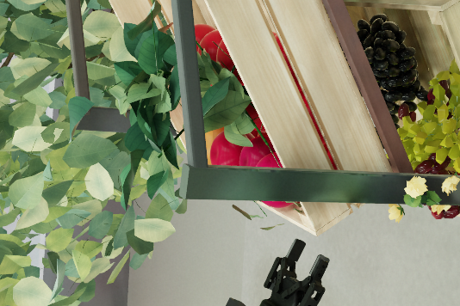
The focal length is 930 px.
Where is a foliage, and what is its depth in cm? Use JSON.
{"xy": [155, 45], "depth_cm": 127.3}
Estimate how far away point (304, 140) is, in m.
1.20
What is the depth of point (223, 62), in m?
1.36
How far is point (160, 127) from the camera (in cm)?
131.5
